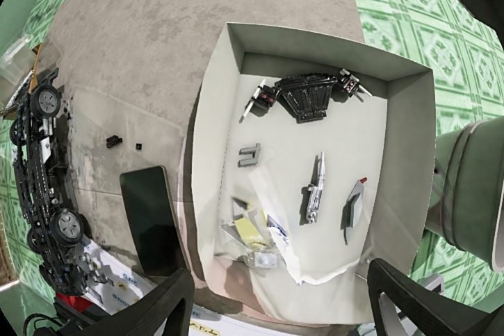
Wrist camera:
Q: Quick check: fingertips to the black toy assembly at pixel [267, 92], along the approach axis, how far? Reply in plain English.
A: In the gripper's forward direction, the gap from the tips to the black toy assembly measures 17.1 centimetres.
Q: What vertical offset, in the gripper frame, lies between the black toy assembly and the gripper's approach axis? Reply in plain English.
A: The TCP, moving up or down in the tool frame to center on the black toy assembly, needs to go 7.1 centimetres up.
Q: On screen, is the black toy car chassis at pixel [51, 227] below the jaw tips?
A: No.
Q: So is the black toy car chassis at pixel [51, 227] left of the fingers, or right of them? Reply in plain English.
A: With respect to the fingers, the black toy car chassis is located on the left.
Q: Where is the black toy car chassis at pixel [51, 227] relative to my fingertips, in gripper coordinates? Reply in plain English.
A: The TCP reaches the black toy car chassis at pixel [51, 227] after a tool-frame translation of 28.6 centimetres left, 5.7 centimetres down and 5.1 centimetres forward.
